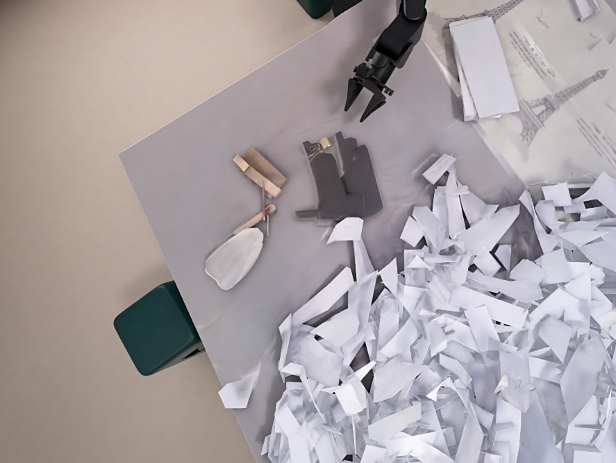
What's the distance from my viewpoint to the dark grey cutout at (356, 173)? about 0.796 metres
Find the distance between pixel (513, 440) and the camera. about 0.590 metres
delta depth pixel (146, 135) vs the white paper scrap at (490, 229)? about 1.043 metres
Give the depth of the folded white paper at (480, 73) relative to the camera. about 0.723 metres
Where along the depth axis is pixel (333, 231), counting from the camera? about 0.765 metres
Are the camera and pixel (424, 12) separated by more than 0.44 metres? yes
